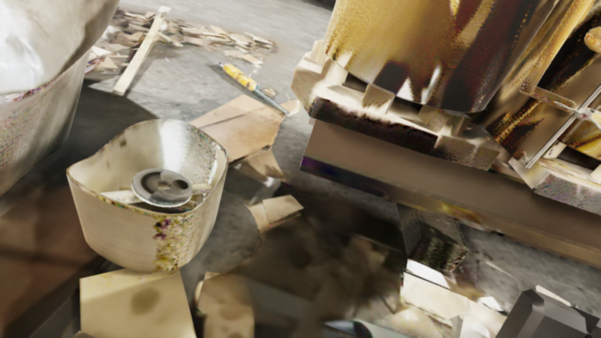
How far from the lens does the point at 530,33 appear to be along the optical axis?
289mm

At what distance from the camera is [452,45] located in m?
0.276

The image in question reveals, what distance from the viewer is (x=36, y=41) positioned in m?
0.187

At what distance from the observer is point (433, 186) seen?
1.317ft

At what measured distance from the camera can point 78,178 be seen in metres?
0.242

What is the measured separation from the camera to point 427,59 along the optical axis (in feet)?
0.935

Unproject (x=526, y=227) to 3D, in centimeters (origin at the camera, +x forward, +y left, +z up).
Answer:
(41.1, -29.6, -7.6)

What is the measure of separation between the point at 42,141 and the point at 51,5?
0.504 feet

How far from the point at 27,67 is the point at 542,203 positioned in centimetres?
51.6

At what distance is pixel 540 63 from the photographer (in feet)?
0.847

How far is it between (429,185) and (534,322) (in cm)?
18.1

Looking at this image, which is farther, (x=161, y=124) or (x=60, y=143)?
(x=60, y=143)

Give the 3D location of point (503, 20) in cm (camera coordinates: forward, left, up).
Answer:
(26.7, -17.2, 12.6)

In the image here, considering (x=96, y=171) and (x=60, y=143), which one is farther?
(x=60, y=143)

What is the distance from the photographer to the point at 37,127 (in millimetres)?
257

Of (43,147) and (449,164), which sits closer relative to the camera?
(43,147)

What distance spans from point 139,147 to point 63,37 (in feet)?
0.412
